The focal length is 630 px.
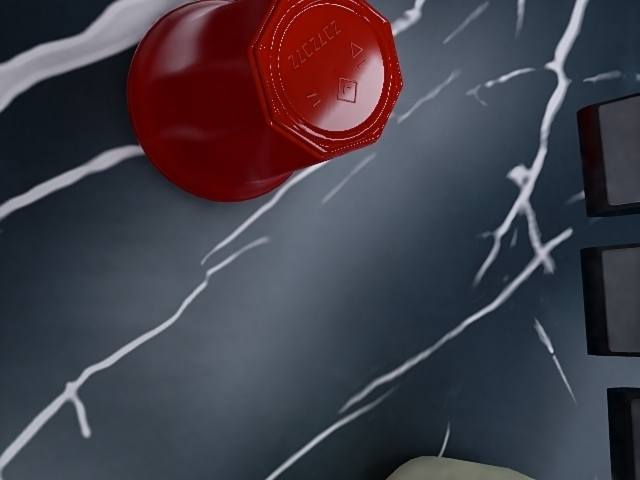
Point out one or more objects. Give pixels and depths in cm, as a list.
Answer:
- red plastic cup (215,107): 18.3 cm

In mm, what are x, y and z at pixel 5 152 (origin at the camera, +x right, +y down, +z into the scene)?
(-101, -28, 202)

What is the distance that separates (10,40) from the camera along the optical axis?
20.1cm

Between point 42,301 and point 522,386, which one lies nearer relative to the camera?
point 42,301

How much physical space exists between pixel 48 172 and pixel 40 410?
80 millimetres

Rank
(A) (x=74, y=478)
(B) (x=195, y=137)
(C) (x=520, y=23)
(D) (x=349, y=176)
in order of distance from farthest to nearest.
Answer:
(C) (x=520, y=23)
(D) (x=349, y=176)
(A) (x=74, y=478)
(B) (x=195, y=137)

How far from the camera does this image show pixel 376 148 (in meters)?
0.275

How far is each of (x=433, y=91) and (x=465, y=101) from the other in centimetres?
2.0

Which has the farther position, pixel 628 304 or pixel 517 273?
pixel 517 273

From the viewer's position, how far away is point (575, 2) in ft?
1.096

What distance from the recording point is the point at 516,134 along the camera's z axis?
0.318m

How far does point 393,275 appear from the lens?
0.284 metres

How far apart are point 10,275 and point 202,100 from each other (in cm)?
8.6

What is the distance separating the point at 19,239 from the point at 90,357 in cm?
4.7

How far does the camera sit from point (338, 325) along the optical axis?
27.1 centimetres

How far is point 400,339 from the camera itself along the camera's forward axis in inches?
11.37

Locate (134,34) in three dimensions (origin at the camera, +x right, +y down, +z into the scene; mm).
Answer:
(-65, -72, 220)

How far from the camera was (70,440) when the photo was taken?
218mm
